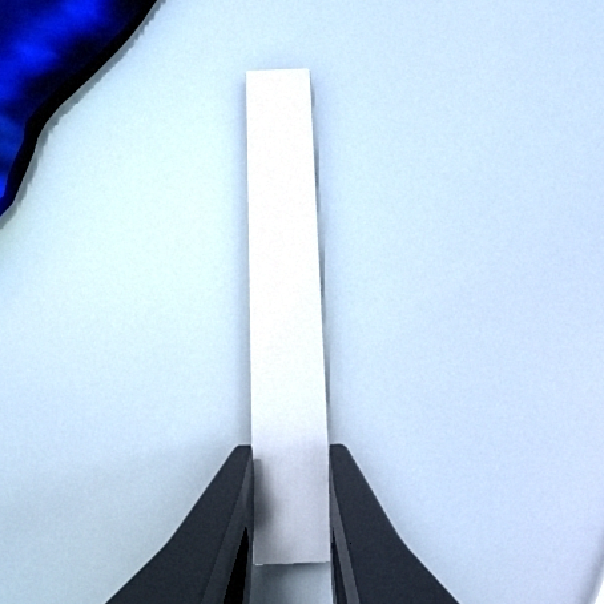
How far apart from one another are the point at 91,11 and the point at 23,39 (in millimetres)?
18

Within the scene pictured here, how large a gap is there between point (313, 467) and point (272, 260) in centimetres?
4.5

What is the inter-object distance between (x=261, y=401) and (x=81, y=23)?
10.0 cm

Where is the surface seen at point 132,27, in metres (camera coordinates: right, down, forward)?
(-0.044, -0.070, 0.139)

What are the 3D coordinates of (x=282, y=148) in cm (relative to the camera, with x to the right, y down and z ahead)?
(-0.5, -3.6, 12.8)

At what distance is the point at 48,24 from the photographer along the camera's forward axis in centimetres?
12.6

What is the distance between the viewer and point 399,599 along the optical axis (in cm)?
6.1

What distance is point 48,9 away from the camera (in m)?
0.126

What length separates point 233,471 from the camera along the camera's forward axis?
0.093 meters

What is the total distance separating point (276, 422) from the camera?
0.369 ft

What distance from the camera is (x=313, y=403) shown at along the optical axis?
0.113 meters

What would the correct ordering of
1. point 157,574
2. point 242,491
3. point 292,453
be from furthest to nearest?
point 292,453, point 242,491, point 157,574

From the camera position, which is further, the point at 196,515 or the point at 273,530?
the point at 273,530

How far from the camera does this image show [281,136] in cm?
12.8

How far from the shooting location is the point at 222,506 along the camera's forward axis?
0.082 meters

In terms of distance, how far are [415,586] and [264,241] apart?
78 millimetres

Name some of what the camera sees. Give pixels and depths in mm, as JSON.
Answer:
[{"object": "white strip", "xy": [296, 526], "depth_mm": 107}]

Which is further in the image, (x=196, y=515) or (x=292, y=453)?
(x=292, y=453)
